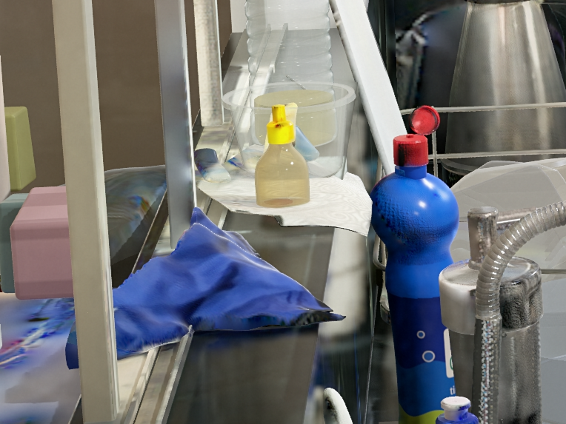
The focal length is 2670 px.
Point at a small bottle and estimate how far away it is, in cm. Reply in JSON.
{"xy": [272, 175], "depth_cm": 191.6}
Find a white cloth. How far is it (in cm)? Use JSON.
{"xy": [324, 197], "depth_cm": 194.4}
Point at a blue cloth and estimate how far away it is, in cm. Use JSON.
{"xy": [237, 285], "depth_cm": 169.9}
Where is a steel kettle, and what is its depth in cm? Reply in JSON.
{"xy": [489, 72], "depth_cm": 280.3}
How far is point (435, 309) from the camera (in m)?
2.123
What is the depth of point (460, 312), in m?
1.886
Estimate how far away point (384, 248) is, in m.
2.512
